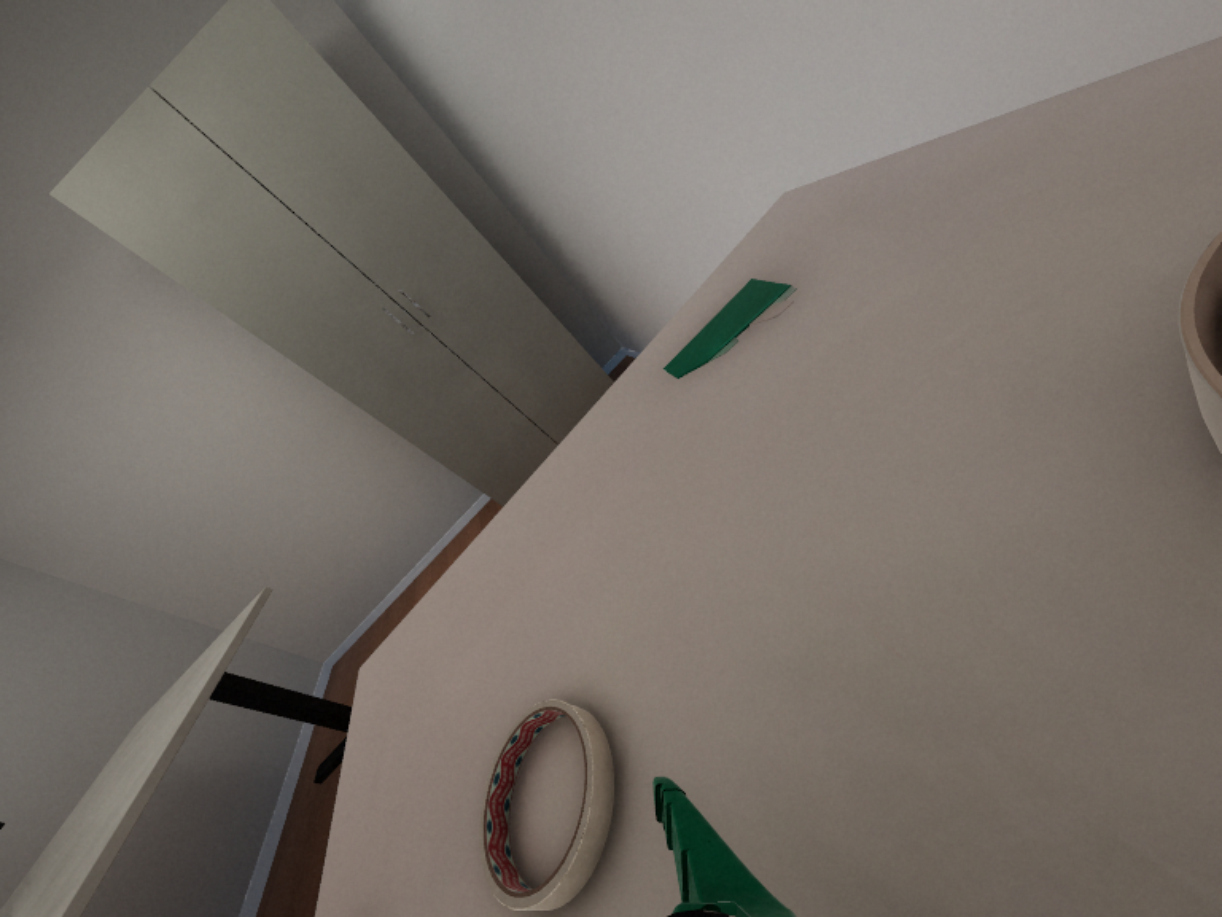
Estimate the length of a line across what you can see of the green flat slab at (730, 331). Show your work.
True size ≈ 13.2 cm
Edge pixels: (690, 372), (779, 283)
Size in the image = √((779 - 690)² + (372 - 283)²) = 126 px
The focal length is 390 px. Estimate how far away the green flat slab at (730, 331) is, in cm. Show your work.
Distance = focal length × true size / size in the image = 390 × 13.2 / 126 = 40.9 cm
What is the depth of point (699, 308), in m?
0.52
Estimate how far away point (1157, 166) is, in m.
0.23
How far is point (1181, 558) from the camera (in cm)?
13.8
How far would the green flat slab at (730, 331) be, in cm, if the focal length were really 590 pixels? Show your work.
Distance = focal length × true size / size in the image = 590 × 13.2 / 126 = 61.8 cm
